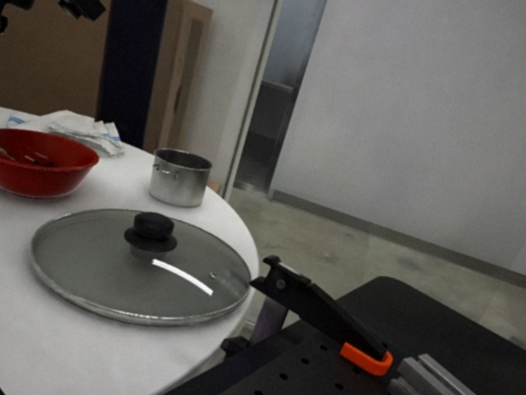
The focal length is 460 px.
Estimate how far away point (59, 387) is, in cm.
33.2
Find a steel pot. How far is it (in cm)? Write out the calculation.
Location: (179, 182)
Opposite edges: (151, 172), (206, 185)
Apparent span = sqrt((206 - 151)**2 + (185 - 172)**2) = 57 px
Physical span ~ 8.7 cm
Depth = focal length * physical span / apparent span = 460 * 8.7 / 57 = 70.2 cm
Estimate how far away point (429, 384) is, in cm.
26.2
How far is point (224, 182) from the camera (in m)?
1.63
